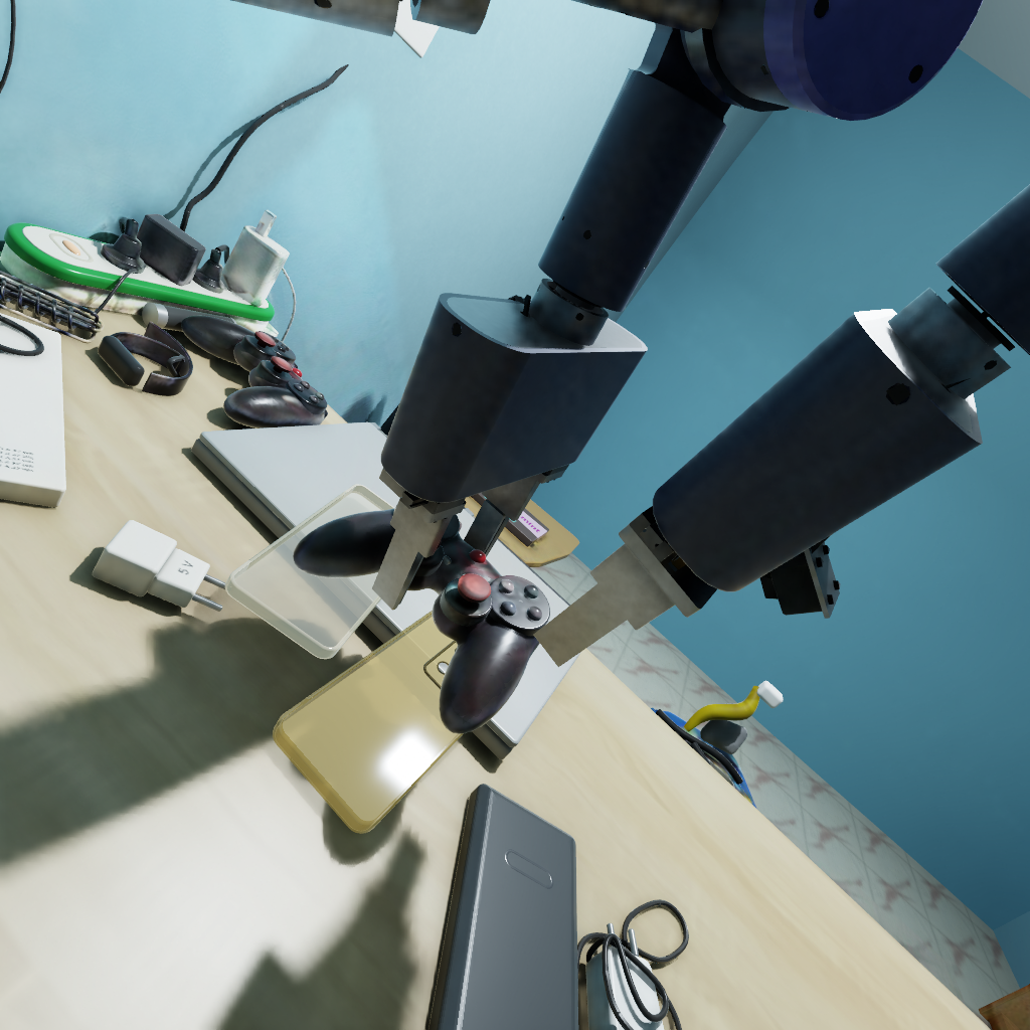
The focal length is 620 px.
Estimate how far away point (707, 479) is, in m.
0.193
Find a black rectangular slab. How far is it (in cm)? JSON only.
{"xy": [519, 861], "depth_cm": 36.2}
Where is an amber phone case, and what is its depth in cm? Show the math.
Pixel: (366, 769)
Opposite edges: (347, 669), (431, 766)
Span in the image = √((431 - 347)² + (766 - 669)²) = 128 px
True span ≈ 8.0 cm
Depth = focal length × true span / span in the image = 620 × 8.0 / 128 = 38.8 cm
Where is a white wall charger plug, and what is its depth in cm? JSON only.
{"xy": [149, 563], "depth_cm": 35.0}
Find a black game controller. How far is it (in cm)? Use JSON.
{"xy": [461, 582], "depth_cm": 34.9}
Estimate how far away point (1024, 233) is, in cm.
17.9
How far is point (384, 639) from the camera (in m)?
0.449
